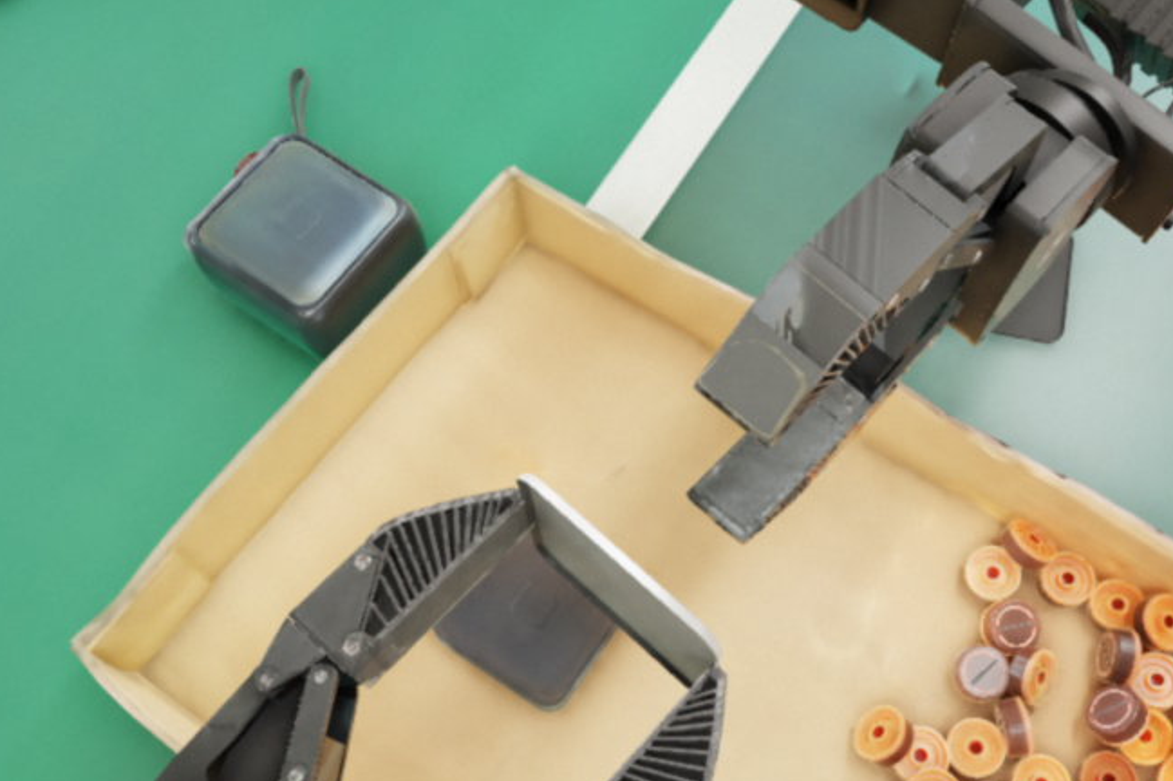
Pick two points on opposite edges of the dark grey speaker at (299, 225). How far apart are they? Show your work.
Real size ≈ 9.3 cm
Edges: (229, 299), (354, 168)
Size in pixels = √((354 - 229)² + (299 - 168)²) = 181 px
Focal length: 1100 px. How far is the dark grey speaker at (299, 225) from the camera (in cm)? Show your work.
Depth = focal length × real size / size in pixels = 1100 × 9.3 / 181 = 56.5 cm
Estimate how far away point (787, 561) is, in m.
0.544
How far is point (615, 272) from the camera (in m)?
0.572
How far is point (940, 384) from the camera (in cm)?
58.4
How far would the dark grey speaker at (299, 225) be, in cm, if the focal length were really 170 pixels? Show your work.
Depth = focal length × real size / size in pixels = 170 × 9.3 / 181 = 8.7 cm
